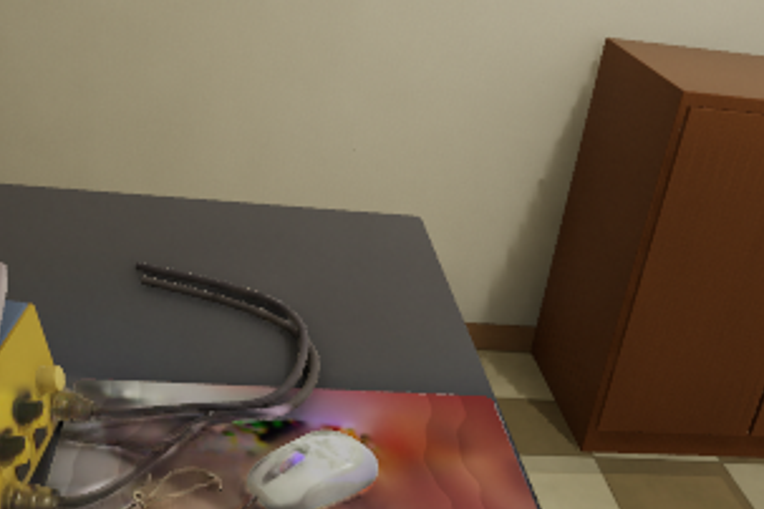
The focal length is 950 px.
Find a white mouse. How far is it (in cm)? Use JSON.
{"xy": [329, 457], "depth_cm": 66.4}
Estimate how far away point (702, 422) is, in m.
2.057
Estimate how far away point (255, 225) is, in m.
1.075
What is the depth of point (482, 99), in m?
2.123
